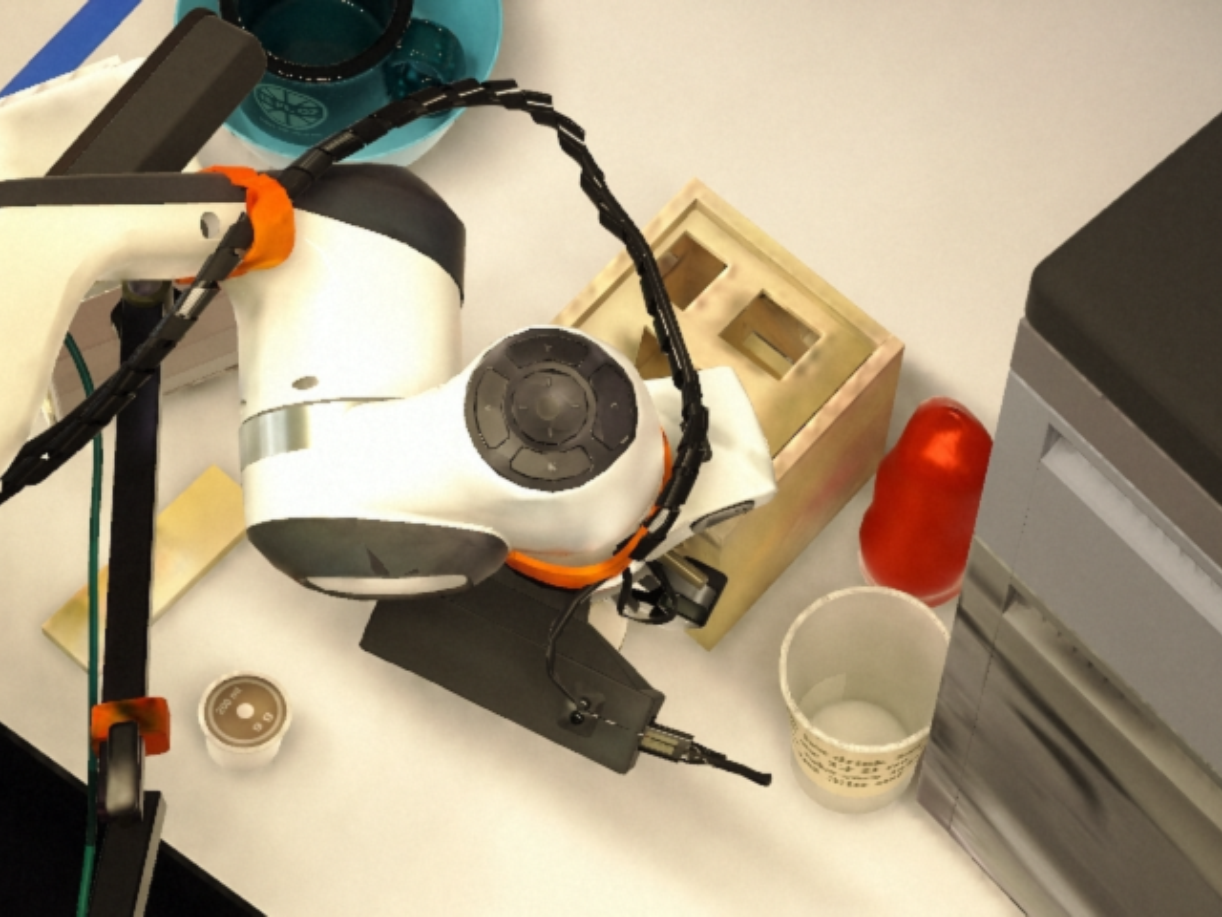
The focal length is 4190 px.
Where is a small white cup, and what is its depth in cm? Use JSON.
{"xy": [249, 717], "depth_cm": 208.9}
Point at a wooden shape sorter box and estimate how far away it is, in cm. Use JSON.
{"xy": [766, 541], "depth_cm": 211.0}
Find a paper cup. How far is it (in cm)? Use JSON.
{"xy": [841, 728], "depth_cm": 214.4}
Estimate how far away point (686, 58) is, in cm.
231.9
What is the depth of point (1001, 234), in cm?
227.6
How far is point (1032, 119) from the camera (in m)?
2.308
